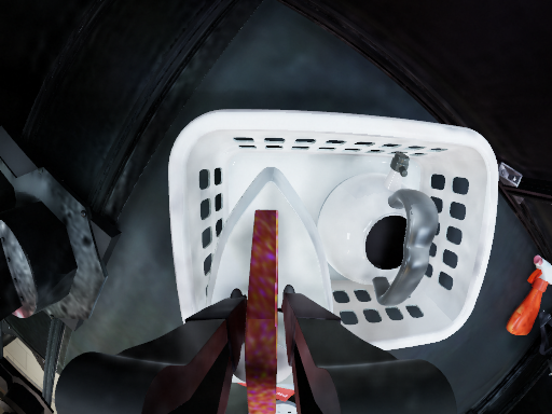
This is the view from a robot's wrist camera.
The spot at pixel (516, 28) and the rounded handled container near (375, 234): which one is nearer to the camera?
the spot at pixel (516, 28)
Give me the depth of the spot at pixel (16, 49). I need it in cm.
17.3 centimetres
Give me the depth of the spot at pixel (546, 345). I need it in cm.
22.5 centimetres
